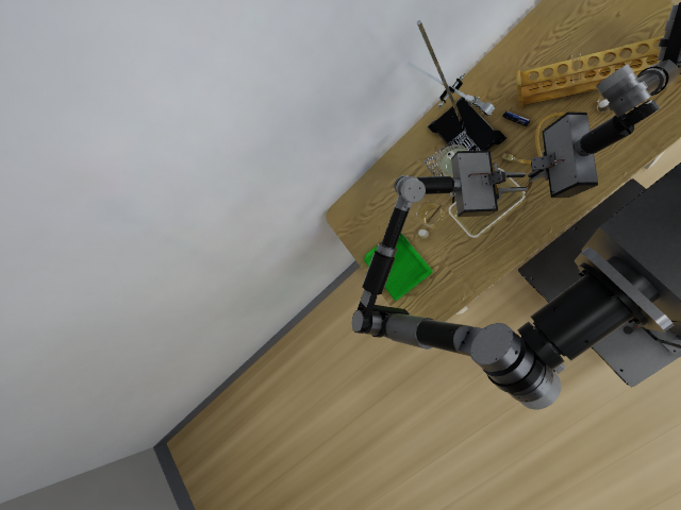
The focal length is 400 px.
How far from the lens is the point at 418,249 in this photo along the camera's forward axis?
4.474 ft

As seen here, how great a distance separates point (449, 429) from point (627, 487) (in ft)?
2.365

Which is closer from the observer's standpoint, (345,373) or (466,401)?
(466,401)

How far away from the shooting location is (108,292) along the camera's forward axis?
117.6cm

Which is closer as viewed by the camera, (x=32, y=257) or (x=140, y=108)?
(x=140, y=108)

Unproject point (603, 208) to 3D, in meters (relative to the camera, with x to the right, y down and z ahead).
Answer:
(0.959, -0.168, 1.454)

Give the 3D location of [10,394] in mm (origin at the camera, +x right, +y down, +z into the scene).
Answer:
(-1061, 449, 1283)

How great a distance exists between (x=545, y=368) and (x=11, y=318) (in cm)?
125.0

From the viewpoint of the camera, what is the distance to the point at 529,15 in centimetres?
129.1

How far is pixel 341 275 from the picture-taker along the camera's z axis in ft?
7.217

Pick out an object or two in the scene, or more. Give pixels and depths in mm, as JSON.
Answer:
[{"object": "wooden test tube rack", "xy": [541, 85], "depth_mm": 1196}, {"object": "black lab stand", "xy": [458, 121], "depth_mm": 1332}, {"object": "clear beaker", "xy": [429, 220], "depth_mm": 1317}]

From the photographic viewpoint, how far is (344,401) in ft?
7.264

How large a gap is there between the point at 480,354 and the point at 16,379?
1.384 meters

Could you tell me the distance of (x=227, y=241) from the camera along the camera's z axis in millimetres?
1329

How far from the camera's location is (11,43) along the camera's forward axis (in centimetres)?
60.0

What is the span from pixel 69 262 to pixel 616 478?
213.3cm

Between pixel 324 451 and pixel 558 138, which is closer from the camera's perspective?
pixel 558 138

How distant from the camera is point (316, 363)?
7.596 ft
